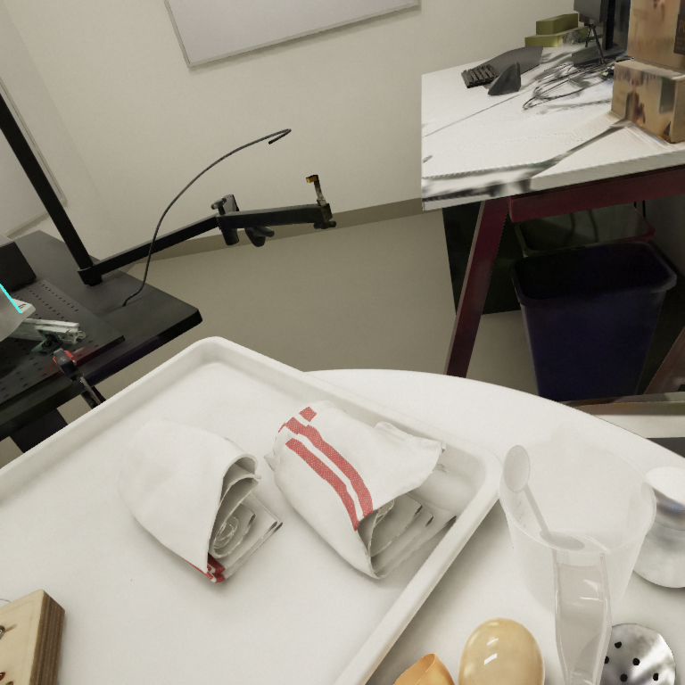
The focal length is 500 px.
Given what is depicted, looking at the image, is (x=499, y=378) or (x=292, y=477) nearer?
(x=292, y=477)

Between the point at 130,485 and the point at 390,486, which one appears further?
the point at 130,485

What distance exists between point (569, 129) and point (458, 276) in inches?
29.08

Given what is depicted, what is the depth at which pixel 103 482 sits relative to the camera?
52.1 cm

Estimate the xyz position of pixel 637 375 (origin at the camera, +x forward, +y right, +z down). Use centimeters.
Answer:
(135.7, 79.8, 8.8)

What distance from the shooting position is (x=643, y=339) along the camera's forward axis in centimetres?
127.9

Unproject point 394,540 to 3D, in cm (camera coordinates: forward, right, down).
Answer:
(38.2, 4.0, 15.2)

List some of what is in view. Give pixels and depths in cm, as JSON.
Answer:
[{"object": "measuring spoon", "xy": [515, 481], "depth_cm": 31.8}, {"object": "white towel", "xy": [179, 468], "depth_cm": 43.6}]

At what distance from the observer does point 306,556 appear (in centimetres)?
39.4

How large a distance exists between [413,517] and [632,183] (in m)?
0.882

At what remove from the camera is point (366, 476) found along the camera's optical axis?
1.210 feet

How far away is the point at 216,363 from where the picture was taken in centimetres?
66.5

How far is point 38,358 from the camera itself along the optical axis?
0.750m

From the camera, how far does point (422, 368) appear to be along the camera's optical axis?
68.84 inches

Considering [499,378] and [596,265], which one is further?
[499,378]

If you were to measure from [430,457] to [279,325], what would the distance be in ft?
6.264

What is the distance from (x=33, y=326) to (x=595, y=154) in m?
1.068

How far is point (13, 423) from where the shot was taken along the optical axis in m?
0.644
